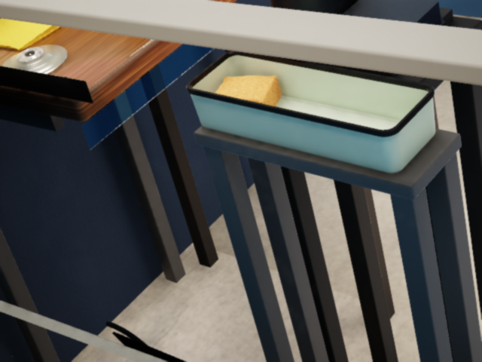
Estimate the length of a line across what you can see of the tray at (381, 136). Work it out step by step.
Physical size ≈ 29.7 cm
Edge pixels: (186, 87), (435, 133)
Size in pixels = √((435 − 186)² + (133 − 87)²) = 253 px
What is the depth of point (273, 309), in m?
1.446
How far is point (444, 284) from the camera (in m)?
1.277
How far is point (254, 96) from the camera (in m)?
1.257
